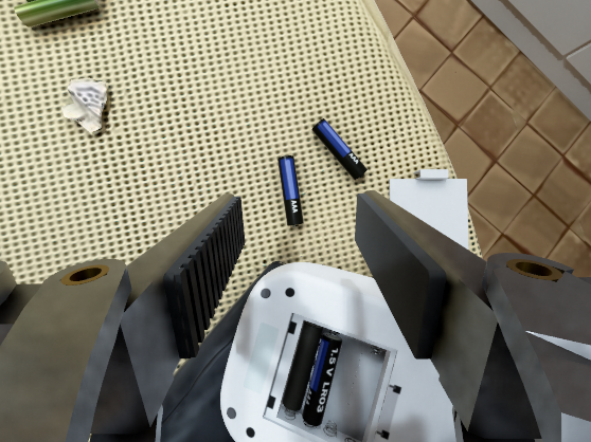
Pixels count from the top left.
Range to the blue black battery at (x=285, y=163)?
170 millimeters

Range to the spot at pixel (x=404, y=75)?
195 millimeters

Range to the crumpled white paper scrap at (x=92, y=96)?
162 millimeters

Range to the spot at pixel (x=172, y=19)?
176 millimeters

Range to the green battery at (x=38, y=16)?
160 millimeters

